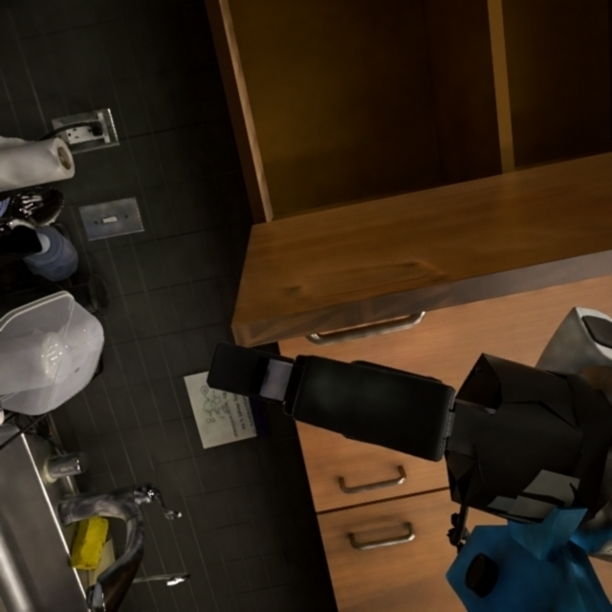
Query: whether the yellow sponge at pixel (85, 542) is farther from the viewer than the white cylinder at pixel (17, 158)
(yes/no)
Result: yes
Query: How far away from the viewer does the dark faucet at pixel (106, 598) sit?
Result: 681 millimetres
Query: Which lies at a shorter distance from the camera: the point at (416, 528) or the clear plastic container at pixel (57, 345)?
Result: the clear plastic container at pixel (57, 345)
